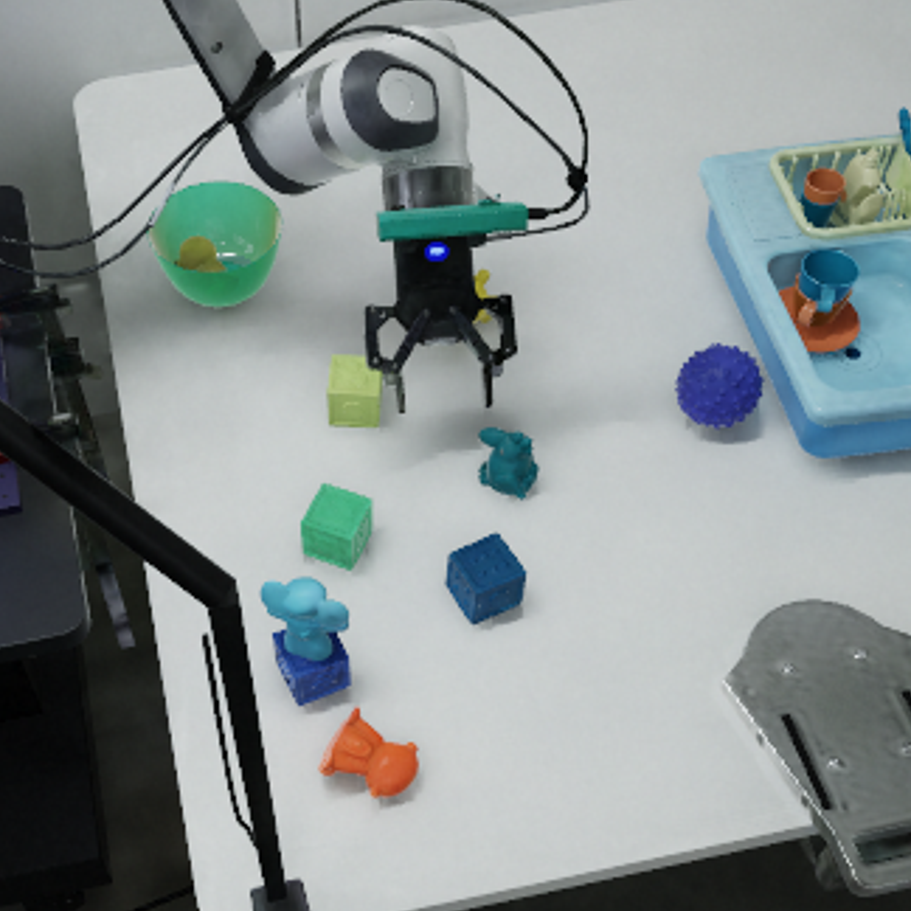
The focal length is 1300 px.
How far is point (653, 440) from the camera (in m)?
1.37
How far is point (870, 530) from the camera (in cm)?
129.3
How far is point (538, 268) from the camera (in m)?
1.51
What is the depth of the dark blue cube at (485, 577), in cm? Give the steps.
True size ≈ 7.6 cm
Edges: (452, 594), (520, 560)
Apparent size = √((520 − 452)² + (594 − 560)²) = 76 px
Distance from the camera = focal length × true size / apparent size = 1300 × 7.6 / 76 = 130.0 cm
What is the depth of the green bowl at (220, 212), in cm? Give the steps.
True size ≈ 15.3 cm
Edges: (185, 297), (243, 183)
Apparent size = √((243 − 185)² + (297 − 183)²) = 128 px
Distance from the camera = focal length × true size / apparent size = 1300 × 15.3 / 128 = 155.4 cm
